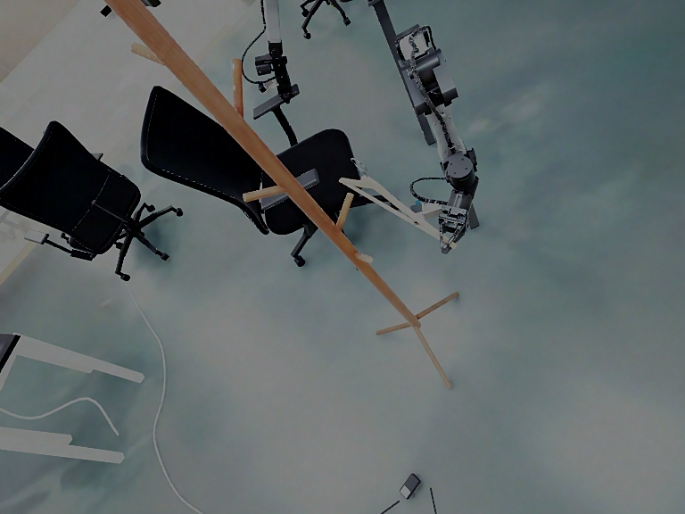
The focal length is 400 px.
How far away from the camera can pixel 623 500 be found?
1.217 meters

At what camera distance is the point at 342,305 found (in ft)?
6.540

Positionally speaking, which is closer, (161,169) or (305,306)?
(161,169)

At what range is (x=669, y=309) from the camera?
4.549 ft

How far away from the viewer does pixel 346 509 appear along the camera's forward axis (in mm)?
1554

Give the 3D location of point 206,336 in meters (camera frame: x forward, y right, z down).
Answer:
(2.309, -0.795, 0.466)

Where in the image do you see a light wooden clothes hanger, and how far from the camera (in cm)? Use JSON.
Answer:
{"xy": [364, 180], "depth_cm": 100.5}

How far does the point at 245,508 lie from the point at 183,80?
5.882ft

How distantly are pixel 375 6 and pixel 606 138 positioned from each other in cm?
116.8

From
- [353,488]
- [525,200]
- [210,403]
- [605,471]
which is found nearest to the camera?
[605,471]

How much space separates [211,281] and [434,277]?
4.681ft

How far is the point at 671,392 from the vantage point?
1284mm

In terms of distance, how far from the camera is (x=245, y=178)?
1.926 m

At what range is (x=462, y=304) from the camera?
172.1 centimetres

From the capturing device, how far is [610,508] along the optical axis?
122.2 cm

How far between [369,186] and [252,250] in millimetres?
1594

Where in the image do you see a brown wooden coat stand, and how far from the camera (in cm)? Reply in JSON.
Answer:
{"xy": [229, 120], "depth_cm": 65.6}

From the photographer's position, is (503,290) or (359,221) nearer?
(503,290)

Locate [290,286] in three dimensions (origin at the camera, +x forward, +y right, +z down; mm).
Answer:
(2203, -291, 162)
